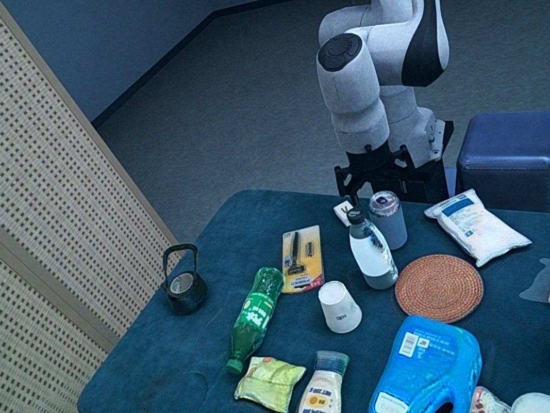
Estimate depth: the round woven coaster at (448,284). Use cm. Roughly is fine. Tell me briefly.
Its depth is about 85cm.
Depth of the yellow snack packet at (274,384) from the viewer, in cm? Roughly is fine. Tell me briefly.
Depth: 82cm.
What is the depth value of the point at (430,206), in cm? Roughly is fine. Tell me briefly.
Estimated at 102cm.
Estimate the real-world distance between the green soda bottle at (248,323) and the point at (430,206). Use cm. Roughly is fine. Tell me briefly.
Roughly 48cm in a straight line.
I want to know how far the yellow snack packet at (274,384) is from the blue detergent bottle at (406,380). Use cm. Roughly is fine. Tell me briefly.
Straight line: 25cm.
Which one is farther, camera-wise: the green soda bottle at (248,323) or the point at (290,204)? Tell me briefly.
The point at (290,204), I'd say.
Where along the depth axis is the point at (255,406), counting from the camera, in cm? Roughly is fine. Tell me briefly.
I'd say 83cm.
